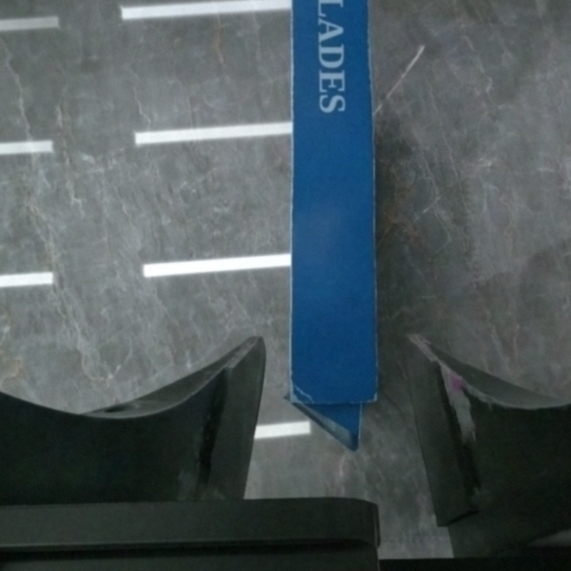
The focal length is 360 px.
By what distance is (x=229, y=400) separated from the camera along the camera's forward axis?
0.346ft

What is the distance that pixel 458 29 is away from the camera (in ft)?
0.893

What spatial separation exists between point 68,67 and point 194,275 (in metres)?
0.184

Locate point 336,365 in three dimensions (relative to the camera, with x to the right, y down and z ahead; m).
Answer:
(0.020, 0.030, 0.128)

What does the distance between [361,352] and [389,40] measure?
0.856 feet

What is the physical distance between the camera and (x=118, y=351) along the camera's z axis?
26.4 centimetres

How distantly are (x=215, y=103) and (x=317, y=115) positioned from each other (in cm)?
16.7

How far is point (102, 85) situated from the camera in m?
0.306

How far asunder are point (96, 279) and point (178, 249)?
5.9 centimetres

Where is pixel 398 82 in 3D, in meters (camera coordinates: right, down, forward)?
(0.087, -0.147, 0.271)

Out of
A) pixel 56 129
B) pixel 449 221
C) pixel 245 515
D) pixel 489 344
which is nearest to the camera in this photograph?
pixel 245 515

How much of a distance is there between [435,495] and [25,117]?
0.359 meters

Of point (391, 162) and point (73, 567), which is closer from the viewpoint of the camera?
point (73, 567)

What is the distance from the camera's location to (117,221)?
0.928ft

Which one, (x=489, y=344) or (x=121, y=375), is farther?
(x=121, y=375)

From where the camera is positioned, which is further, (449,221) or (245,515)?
(449,221)

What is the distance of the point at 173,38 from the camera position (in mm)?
305

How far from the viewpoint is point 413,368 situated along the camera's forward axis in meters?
0.127

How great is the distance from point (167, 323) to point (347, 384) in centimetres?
16.9

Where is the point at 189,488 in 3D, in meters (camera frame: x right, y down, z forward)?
(-0.021, 0.048, 0.085)

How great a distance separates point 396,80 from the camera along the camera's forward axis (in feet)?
0.892

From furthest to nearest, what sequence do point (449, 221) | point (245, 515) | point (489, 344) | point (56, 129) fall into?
point (56, 129)
point (449, 221)
point (489, 344)
point (245, 515)

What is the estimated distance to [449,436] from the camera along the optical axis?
86 mm
